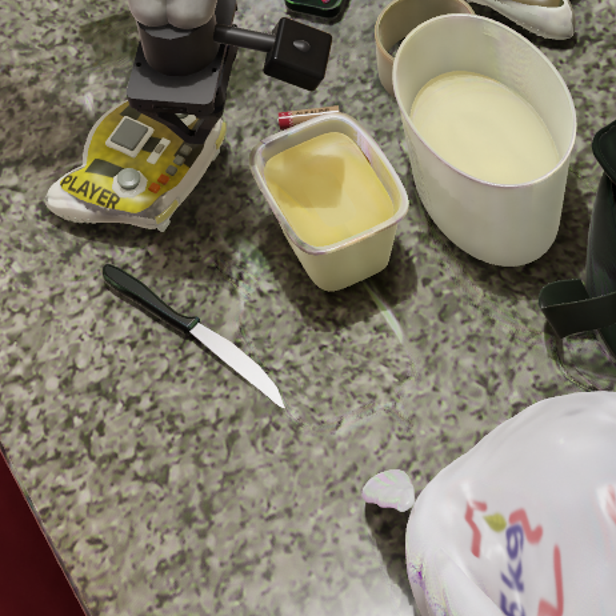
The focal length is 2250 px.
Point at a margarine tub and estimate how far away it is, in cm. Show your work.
Position in the image: (322, 210)
Edges: (297, 125), (378, 273)
Span in the image = sqrt((378 - 297)**2 + (273 - 125)**2) = 169 px
Actual span ~ 13.0 cm
Depth = focal length * actual span / span in the image = 2250 * 13.0 / 169 = 173.1 cm
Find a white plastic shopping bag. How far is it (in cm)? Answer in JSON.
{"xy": [551, 518], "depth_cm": 147.8}
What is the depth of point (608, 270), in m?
1.623
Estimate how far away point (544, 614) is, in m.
1.462
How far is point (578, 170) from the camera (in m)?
1.764
